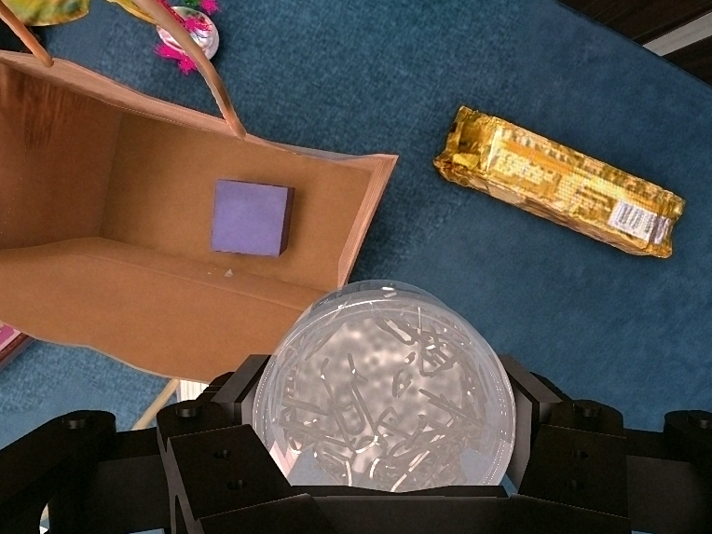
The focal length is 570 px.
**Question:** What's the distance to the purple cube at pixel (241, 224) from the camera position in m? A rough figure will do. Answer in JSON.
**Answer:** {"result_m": 0.41}

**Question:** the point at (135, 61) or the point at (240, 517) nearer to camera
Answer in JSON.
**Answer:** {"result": "point at (240, 517)"}

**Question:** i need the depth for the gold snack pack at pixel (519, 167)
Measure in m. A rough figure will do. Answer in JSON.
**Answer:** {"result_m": 0.42}

